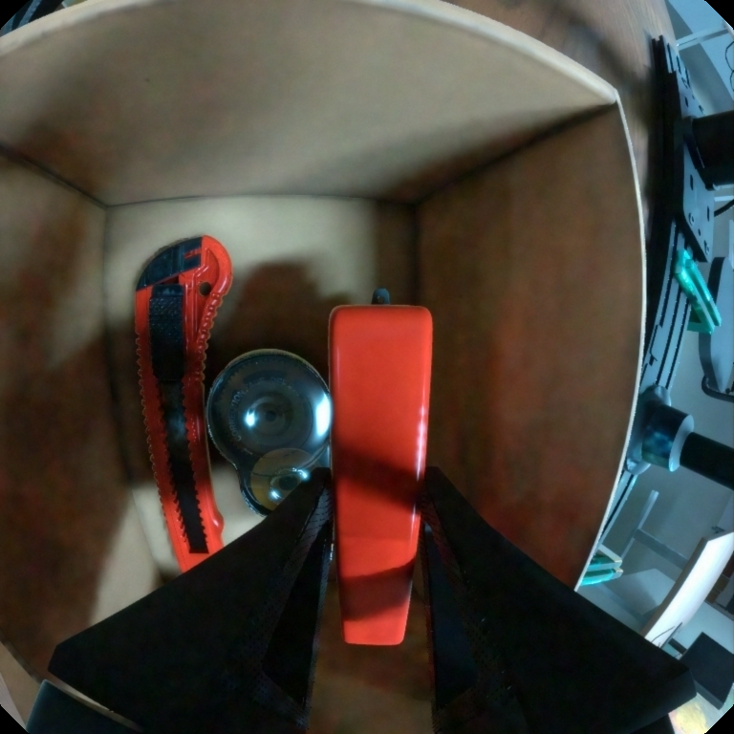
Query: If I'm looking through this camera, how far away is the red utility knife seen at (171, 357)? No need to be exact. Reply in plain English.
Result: Its depth is about 11 cm.
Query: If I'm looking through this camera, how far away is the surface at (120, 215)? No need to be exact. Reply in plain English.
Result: Its depth is about 10 cm.
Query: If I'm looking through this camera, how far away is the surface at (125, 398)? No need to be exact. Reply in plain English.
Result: Its depth is about 11 cm.
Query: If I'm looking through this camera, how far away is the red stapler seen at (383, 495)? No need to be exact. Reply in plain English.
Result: Its depth is about 8 cm.
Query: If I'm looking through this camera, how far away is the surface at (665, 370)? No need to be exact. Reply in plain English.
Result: Its depth is about 18 cm.
